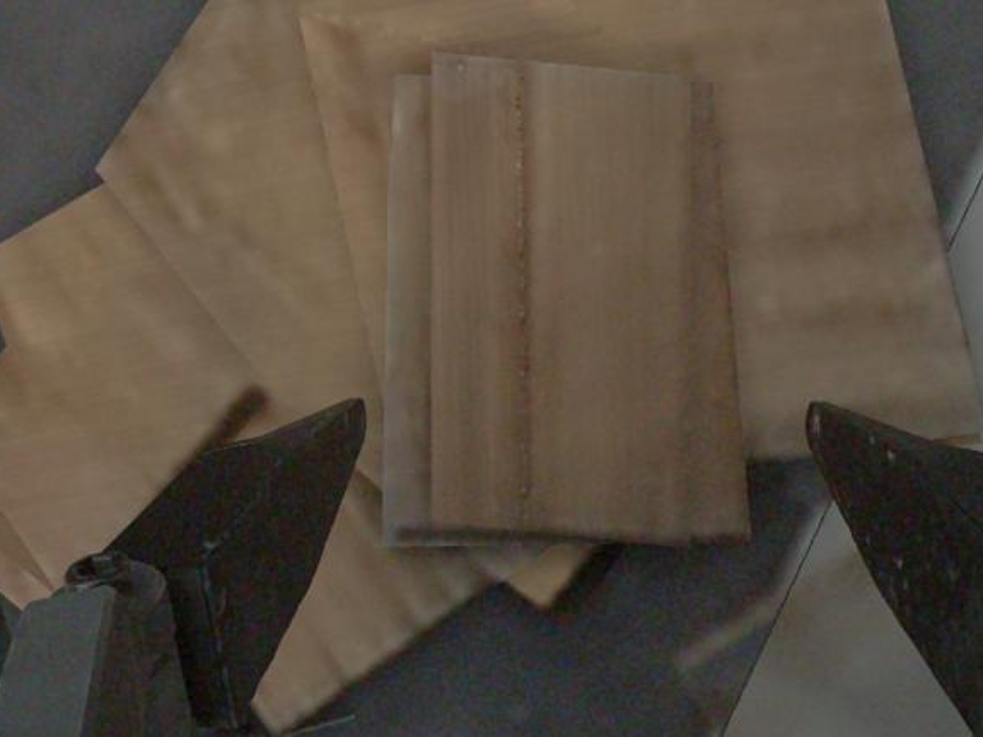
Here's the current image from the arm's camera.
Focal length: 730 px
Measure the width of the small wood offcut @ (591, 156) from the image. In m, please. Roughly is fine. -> 0.06 meters or so.
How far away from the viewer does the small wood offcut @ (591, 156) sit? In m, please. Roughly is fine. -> Approximately 0.18 meters.
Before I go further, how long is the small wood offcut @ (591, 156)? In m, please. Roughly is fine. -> 0.11 meters or so.
